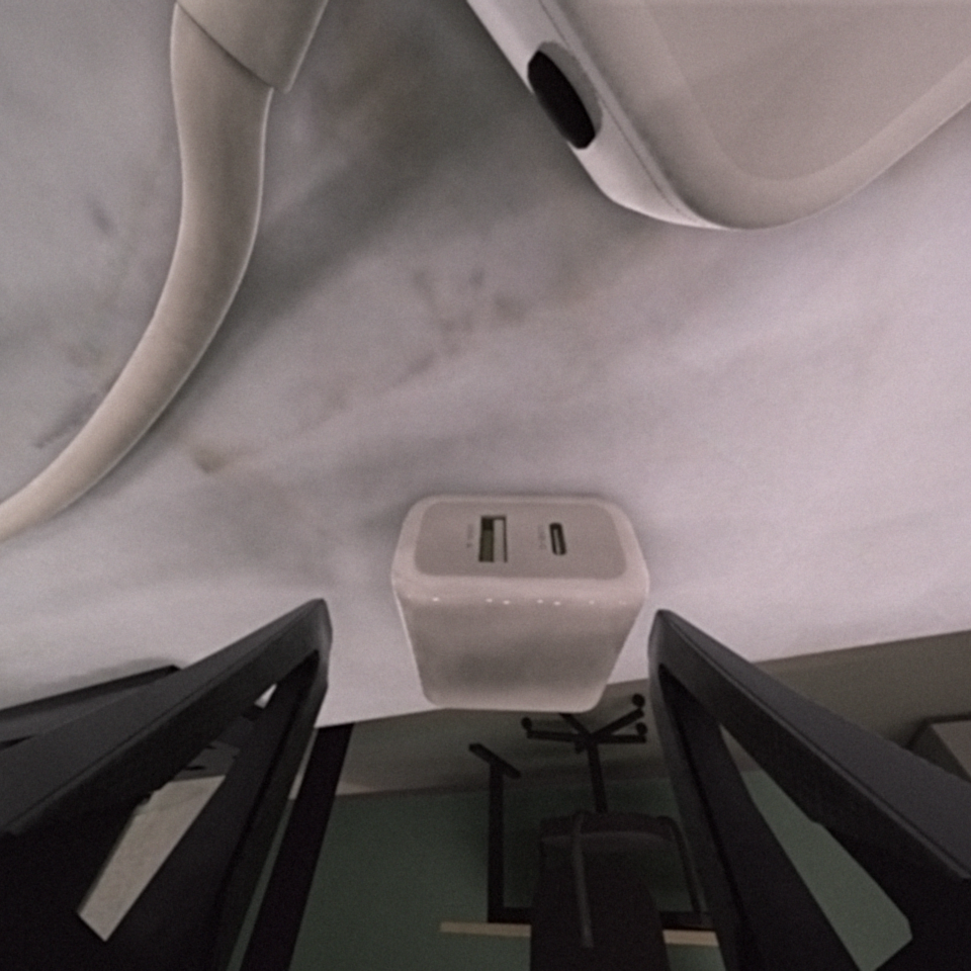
Input: How far ahead, along the approach direction, is the spot at column 34, row 701 from the gripper fingers? Tell me briefly.
Output: 4.0 centimetres from the fingertips.
Input: What lateral offset separates the spot at column 34, row 701 from the gripper's fingertips? Tell me briefly.
Output: About 21.1 centimetres left.
Input: In the camera on the hand, the spot at column 34, row 701 is how much up or down from the gripper center line? Tell me briefly.
Output: Roughly 9.3 centimetres down.
